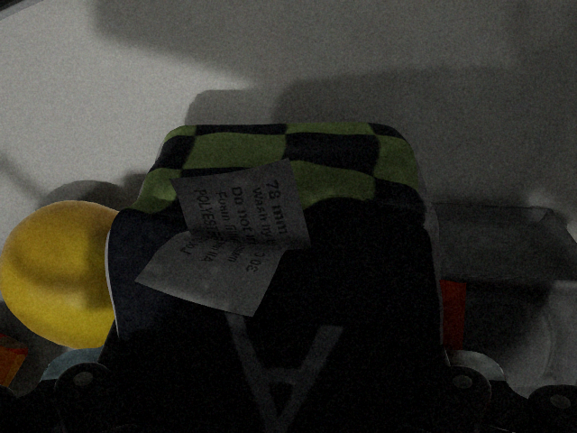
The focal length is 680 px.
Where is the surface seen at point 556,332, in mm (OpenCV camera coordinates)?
(91, 39, 231)

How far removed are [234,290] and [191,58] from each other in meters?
0.140

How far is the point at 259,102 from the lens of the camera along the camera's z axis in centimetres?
24.8

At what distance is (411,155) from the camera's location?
0.192m

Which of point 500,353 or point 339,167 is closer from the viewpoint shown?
point 339,167

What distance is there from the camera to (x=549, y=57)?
240 millimetres

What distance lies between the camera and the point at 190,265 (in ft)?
0.396

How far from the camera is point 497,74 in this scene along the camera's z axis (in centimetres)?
24.3

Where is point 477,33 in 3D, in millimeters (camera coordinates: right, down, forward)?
(65, -63, 236)

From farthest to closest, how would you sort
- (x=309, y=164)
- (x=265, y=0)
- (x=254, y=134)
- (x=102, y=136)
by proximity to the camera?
(x=102, y=136), (x=265, y=0), (x=254, y=134), (x=309, y=164)

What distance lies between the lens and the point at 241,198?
12.3cm

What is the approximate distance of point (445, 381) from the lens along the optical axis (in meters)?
0.142

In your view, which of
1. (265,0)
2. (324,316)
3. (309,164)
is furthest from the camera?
(265,0)

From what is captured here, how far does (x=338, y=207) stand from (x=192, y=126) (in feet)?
0.238

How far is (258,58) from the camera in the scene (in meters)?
0.240

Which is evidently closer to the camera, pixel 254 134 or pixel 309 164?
pixel 309 164

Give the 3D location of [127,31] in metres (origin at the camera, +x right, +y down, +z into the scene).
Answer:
(-0.056, -0.064, 0.236)

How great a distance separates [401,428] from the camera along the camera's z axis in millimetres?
124

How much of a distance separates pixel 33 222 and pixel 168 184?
0.089m

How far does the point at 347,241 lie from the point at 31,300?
12.6 cm

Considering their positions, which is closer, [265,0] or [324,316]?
[324,316]

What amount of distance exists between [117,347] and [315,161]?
0.220 ft

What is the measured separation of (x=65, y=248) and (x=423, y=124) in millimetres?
134
